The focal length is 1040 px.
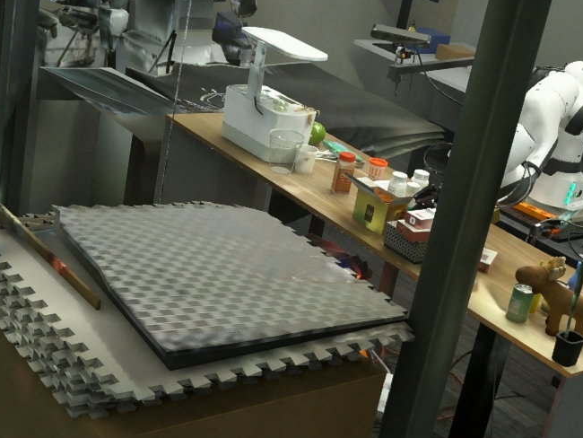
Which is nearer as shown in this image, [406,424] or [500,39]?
[500,39]

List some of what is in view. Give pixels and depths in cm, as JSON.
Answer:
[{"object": "foam mat", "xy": [148, 268], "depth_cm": 207.6}, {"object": "foam mats", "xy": [111, 370], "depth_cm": 179.2}]

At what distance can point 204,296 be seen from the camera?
2.02 metres

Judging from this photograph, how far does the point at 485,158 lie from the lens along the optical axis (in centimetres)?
200.7

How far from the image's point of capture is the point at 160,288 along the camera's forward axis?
2002mm

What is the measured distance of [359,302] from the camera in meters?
2.17

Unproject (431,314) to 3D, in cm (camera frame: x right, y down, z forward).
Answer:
(28.9, 19.7, 213.4)

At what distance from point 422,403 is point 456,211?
17.44 inches

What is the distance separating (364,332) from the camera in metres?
2.10

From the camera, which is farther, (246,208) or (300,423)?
(246,208)

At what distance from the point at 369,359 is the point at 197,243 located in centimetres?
45.3

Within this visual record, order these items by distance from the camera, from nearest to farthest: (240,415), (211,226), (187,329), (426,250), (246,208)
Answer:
1. (187,329)
2. (240,415)
3. (426,250)
4. (211,226)
5. (246,208)

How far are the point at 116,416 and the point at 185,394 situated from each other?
0.505 feet

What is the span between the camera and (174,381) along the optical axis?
179.8 centimetres

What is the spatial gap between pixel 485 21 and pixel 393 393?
32.32 inches

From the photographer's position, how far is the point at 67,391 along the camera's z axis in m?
1.86

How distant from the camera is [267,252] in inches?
91.20

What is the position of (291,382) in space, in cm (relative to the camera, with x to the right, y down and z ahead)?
(0.1, 33.4, 211.8)
